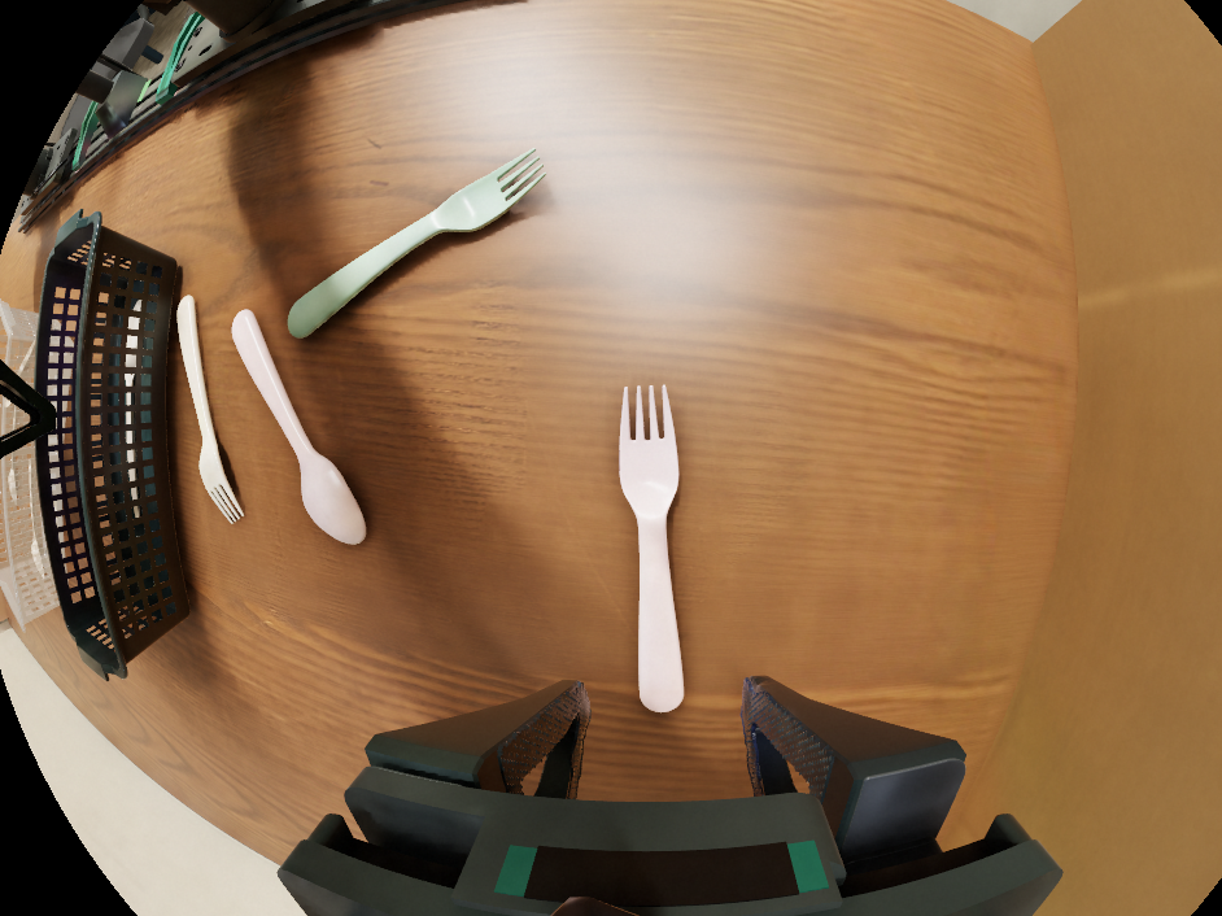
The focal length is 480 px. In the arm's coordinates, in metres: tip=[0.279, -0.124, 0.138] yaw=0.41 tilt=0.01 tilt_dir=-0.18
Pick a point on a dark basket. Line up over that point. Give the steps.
Dark basket: at (161, 587)
Going straight down, the gripper lands at: (664, 598)
Gap right in the image ≈ -0.345 m
Gap up in the image ≈ -0.020 m (as if seen from straight overhead; perspective puts the point's pixel above the landing spot)
Image right, in the arm's axes = (cos(yaw), sin(yaw)) = (cos(0.41), sin(0.41)) = (0.917, 0.399)
Image up, in the arm's axes = (-sin(yaw), cos(yaw)) = (-0.399, 0.917)
Move = gap right · image right + gap up · image up = -0.345 · (0.917, 0.399) + (-0.020) · (-0.399, 0.917) = (-0.308, -0.156) m
Target = tip + move = (0.279, -0.124) + (-0.308, -0.156) = (-0.029, -0.280) m
Distance to move = √((-0.308)² + (-0.156)²) = 0.345 m
Already lined up (within 0.02 m)? 0.345 ≥ 0.02, so no
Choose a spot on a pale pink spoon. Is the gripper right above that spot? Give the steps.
Pale pink spoon: at (330, 511)
Going straight down, the gripper lands at: (664, 598)
Gap right in the image ≈ -0.169 m
Gap up in the image ≈ 0.037 m
Image right, in the arm's axes = (cos(yaw), sin(yaw)) = (cos(0.41), sin(0.41)) = (0.917, 0.399)
Image up, in the arm's axes = (-sin(yaw), cos(yaw)) = (-0.399, 0.917)
Move = gap right · image right + gap up · image up = -0.169 · (0.917, 0.399) + 0.037 · (-0.399, 0.917) = (-0.170, -0.034) m
Target = tip + move = (0.279, -0.124) + (-0.170, -0.034) = (0.109, -0.158) m
Distance to move = √((-0.170)² + (-0.034)²) = 0.173 m
Lined up (within 0.02 m)? 0.173 ≥ 0.02, so no
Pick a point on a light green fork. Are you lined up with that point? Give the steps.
Light green fork: at (484, 201)
Going straight down, the gripper lands at: (664, 598)
Gap right in the image ≈ -0.085 m
Gap up in the image ≈ 0.186 m
Image right, in the arm's axes = (cos(yaw), sin(yaw)) = (cos(0.41), sin(0.41)) = (0.917, 0.399)
Image up, in the arm's axes = (-sin(yaw), cos(yaw)) = (-0.399, 0.917)
Move = gap right · image right + gap up · image up = -0.085 · (0.917, 0.399) + 0.186 · (-0.399, 0.917) = (-0.152, 0.137) m
Target = tip + move = (0.279, -0.124) + (-0.152, 0.137) = (0.127, 0.013) m
Distance to move = √((-0.152)² + 0.137²) = 0.205 m
Lined up (within 0.02 m)? 0.205 ≥ 0.02, so no
